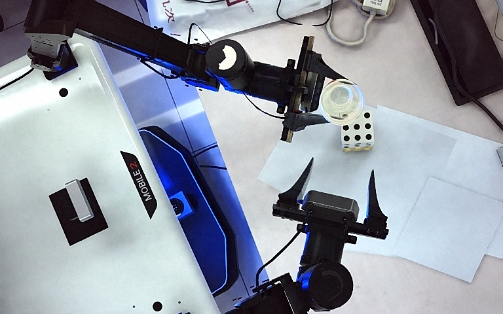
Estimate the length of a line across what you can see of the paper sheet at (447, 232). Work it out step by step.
True span: about 15.9 cm
Endpoints: (434, 269), (464, 189)
Apparent span = sqrt((464 - 434)^2 + (269 - 189)^2) = 85 px
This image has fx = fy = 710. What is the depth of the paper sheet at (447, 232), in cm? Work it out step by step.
Distance = focal length * true span / apparent span = 710 * 15.9 / 85 = 132.8 cm
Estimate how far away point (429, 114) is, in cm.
135.3
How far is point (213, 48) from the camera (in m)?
1.08
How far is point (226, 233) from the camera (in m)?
2.01
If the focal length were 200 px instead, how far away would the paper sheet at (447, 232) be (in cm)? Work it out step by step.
Distance = focal length * true span / apparent span = 200 * 15.9 / 85 = 37.4 cm
